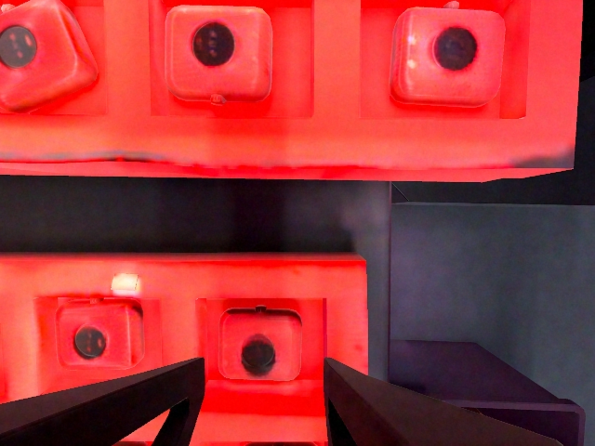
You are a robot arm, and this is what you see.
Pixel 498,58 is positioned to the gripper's right.
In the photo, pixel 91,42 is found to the left of the gripper.
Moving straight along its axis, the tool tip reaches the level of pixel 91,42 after 1.9 cm.
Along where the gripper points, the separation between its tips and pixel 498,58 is 0.8 cm.
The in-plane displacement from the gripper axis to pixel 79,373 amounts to 10.2 cm left and 2.6 cm down.
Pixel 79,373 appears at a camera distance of 14.4 cm.
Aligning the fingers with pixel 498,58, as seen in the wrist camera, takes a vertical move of 11.7 cm up.
